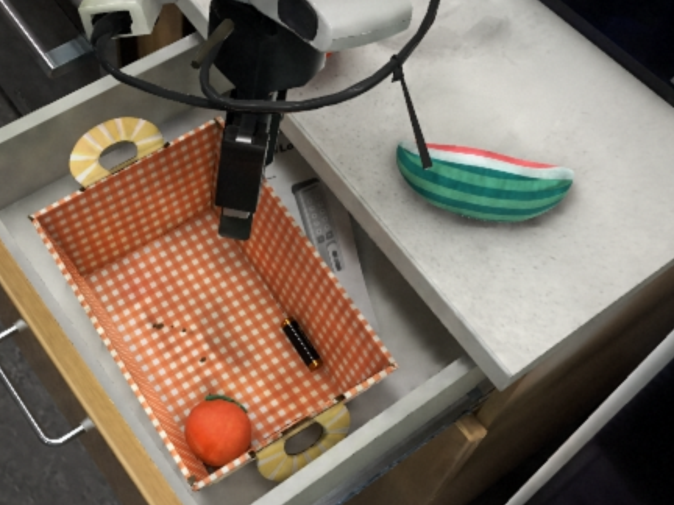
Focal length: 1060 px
Please report the distance between the lens and the watermelon slice plush toy at (484,192).
1. 28.5cm 2. 77.2cm 3. 46.9cm 4. 127.0cm
2. 77.2cm
Give me the range from the camera to pixel (61,53).
1. 119.2cm 2. 236.2cm 3. 60.1cm
1. 119.2cm
Estimate the camera's range to the red plush toy at (217,421).
1. 121.3cm 2. 81.0cm 3. 181.5cm
2. 81.0cm
Which one is more distant from the lens: the battery at (289,331) or pixel (245,53)?
1. the battery at (289,331) 2. pixel (245,53)
1. the battery at (289,331)
What is the depth value of pixel (490,460)?
1. 190.0cm 2. 119.2cm
2. 119.2cm
Which would the camera see as farther away: pixel (649,432) or pixel (465,320)?
1. pixel (465,320) 2. pixel (649,432)
1. pixel (465,320)
How far are the red plush toy at (217,421) and pixel (91,16) from each other?
1. 75.3cm 2. 35.0cm
2. 35.0cm
What is the depth separation between pixel (91,16) and pixel (649,14), the farther of the two?
1. 78.4cm 2. 32.4cm 3. 50.4cm
2. 32.4cm
